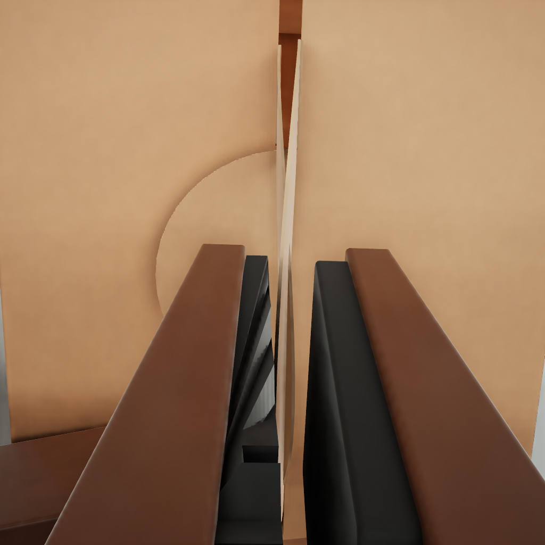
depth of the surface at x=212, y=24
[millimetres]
I'd estimate 101 millimetres.
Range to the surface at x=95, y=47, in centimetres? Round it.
It's roughly 10 centimetres from the lens.
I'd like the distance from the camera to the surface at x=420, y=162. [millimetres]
Approximately 102 millimetres.
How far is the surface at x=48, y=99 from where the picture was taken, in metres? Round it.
Roughly 0.11 metres.
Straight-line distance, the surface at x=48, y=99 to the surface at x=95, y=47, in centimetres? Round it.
approx 1 centimetre
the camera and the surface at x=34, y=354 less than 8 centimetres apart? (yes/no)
No
